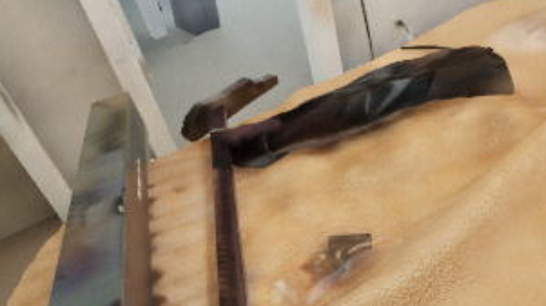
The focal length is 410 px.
Camera-wise, the spot at pixel (x=512, y=91) or the small clear bag at (x=327, y=265), which is closer? Answer in a sentence.
When the spot at pixel (x=512, y=91) and the small clear bag at (x=327, y=265) are compared by distance to the camera, the closer is the small clear bag at (x=327, y=265).

What's the camera's distance to the black fabric bag at (x=474, y=69)? Answer in a sentence.
Seen from the camera, the black fabric bag at (x=474, y=69) lies at a depth of 52.1 cm.

Is it the spot at pixel (x=196, y=120) or the spot at pixel (x=412, y=283) that's farther from the camera? Answer in a sentence.
Of the two, the spot at pixel (x=196, y=120) and the spot at pixel (x=412, y=283), the farther is the spot at pixel (x=196, y=120).

Based on this photo, what's the distance between the spot at pixel (x=512, y=91) and the black fabric bag at (x=474, y=69)? Answer in a sentence.
As the crow flies, the spot at pixel (x=512, y=91) to the black fabric bag at (x=474, y=69) is 5.4 cm.

please estimate depth for the spot at pixel (x=77, y=294)
Answer in a sentence.
The spot at pixel (x=77, y=294) is at a depth of 35.6 cm.

How much extra distance from the camera does the spot at pixel (x=249, y=84) have compared with the spot at pixel (x=238, y=248)? Answer in a sentence.
The difference in camera distance, the spot at pixel (x=249, y=84) minus the spot at pixel (x=238, y=248), is 26.2 cm.

The spot at pixel (x=196, y=120) to the small clear bag at (x=327, y=265), how far? Answer in a sentence.
The Euclidean distance from the spot at pixel (x=196, y=120) to the small clear bag at (x=327, y=265) measures 33.1 cm.

Report the depth value at the spot at pixel (x=429, y=236). Answer in a sentence.
Seen from the camera, the spot at pixel (x=429, y=236) lies at a depth of 36.8 cm.

